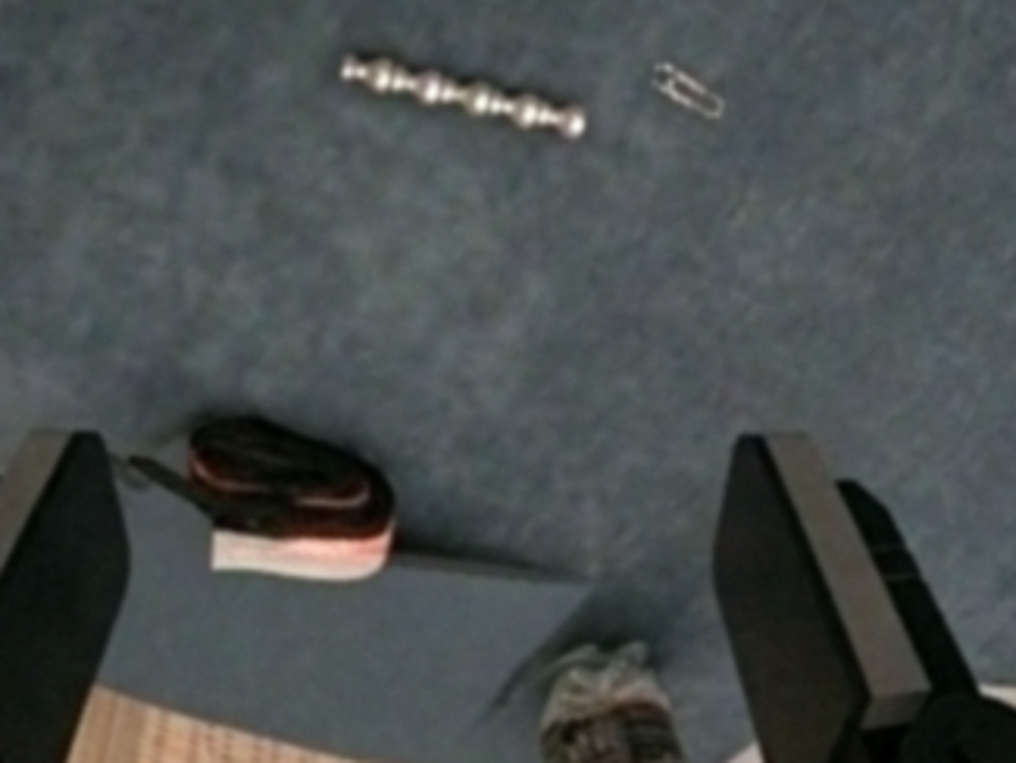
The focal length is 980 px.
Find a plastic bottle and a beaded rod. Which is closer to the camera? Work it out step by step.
Plastic bottle: pixel (561, 702), depth ≈ 44.8 cm
Beaded rod: pixel (473, 101), depth ≈ 30.7 cm
Compare the depths: 30.7 < 44.8
Answer: beaded rod
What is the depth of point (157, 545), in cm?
41.3
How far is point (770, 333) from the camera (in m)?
0.372
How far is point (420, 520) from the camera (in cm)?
41.1
